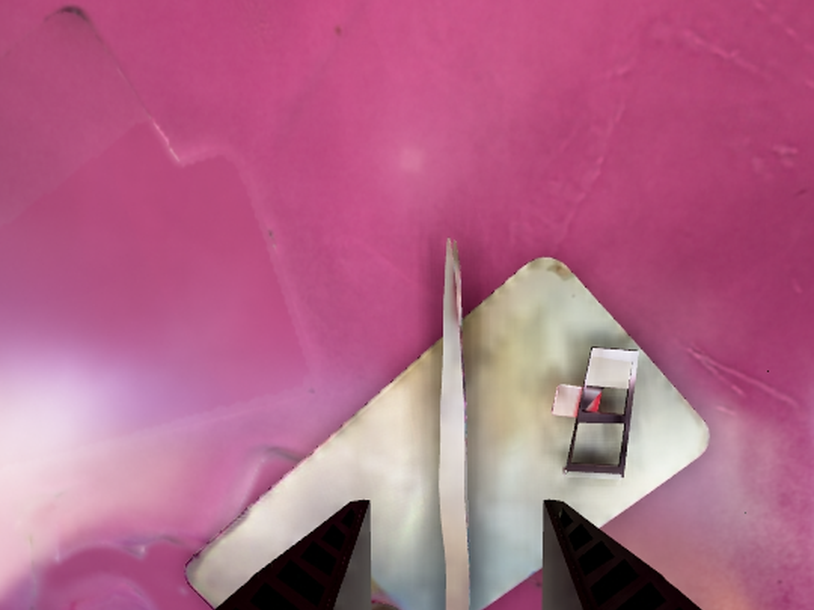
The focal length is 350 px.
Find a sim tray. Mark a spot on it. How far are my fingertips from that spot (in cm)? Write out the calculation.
Where the fingertips would meet: pixel (456, 551), depth ≈ 7.9 cm
Sim tray: pixel (621, 371), depth ≈ 9.5 cm
Forward = object depth − fingertip depth = 9.5 − 7.9 = 1.6 cm
Right of the fingertips ≈ 4.5 cm
Down from the fingertips ≈ -3.7 cm
Straight-line distance = √(forward² + right² + down²) = √(1.6² + 4.5² + (-3.7)²) = 6.0 cm
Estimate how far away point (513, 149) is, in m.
0.094
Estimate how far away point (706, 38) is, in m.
0.087
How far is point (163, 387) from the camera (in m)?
0.111
